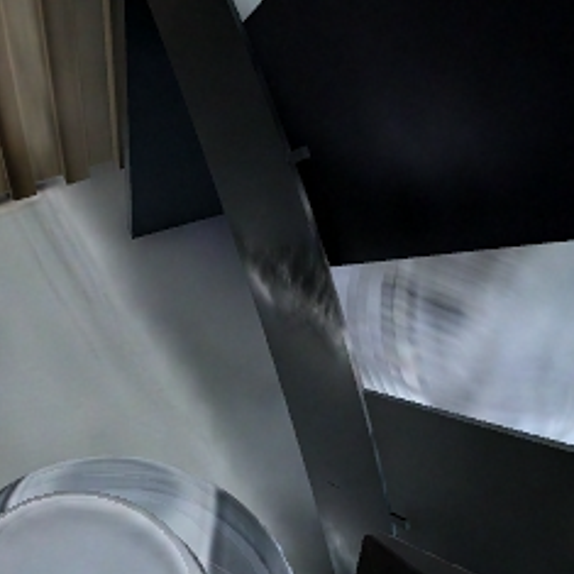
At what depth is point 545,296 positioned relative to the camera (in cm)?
13.6

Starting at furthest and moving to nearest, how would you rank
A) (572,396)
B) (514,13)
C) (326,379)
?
(326,379) > (572,396) > (514,13)

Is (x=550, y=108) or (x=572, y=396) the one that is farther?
(x=572, y=396)

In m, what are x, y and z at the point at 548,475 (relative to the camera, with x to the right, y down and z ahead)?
(0.054, 0.036, 0.110)

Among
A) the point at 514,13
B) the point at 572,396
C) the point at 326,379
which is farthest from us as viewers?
the point at 326,379

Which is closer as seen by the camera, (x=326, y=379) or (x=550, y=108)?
(x=550, y=108)

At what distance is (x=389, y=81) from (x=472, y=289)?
53mm

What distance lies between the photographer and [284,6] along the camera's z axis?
13.5 centimetres

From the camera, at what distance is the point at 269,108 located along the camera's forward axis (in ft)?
0.514

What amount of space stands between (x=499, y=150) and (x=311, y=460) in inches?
5.69

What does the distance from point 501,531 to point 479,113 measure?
3.60 inches

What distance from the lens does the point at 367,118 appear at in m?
0.127

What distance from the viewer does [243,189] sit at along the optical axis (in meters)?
0.188

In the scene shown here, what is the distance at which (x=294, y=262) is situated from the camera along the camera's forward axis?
0.576 feet

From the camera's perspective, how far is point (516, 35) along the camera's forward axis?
8.5cm

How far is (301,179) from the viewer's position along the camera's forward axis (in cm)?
16.1

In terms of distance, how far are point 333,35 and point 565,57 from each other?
5.9 cm

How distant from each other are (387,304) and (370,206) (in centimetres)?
3.0

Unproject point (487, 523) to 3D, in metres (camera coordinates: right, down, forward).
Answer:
(0.050, 0.055, 0.132)

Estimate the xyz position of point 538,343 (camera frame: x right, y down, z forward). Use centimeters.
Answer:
(6.0, 1.3, 13.5)

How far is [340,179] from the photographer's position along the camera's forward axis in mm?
145

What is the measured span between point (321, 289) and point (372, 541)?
9.5 centimetres
